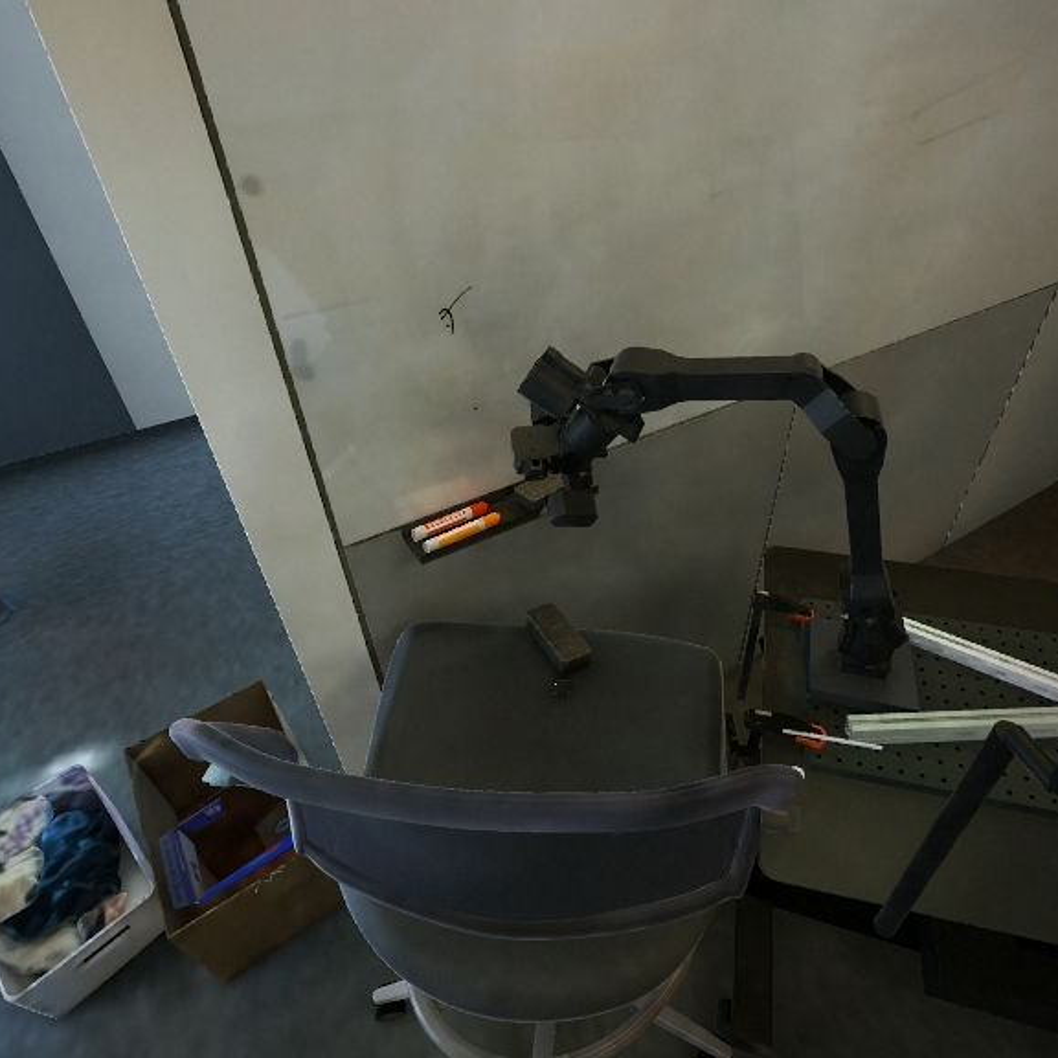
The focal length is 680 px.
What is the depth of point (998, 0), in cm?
110.2
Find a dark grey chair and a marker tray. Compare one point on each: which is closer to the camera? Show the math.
Dark grey chair: at (581, 904), depth ≈ 58.3 cm
Marker tray: at (507, 517), depth ≈ 105.6 cm
Depths: 58.3 < 105.6
Closer to the camera: dark grey chair
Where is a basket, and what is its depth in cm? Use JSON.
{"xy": [46, 889], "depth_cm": 132.2}
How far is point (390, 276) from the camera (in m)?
0.809
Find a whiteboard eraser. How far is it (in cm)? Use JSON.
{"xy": [555, 632], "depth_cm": 102.5}
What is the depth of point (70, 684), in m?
1.927
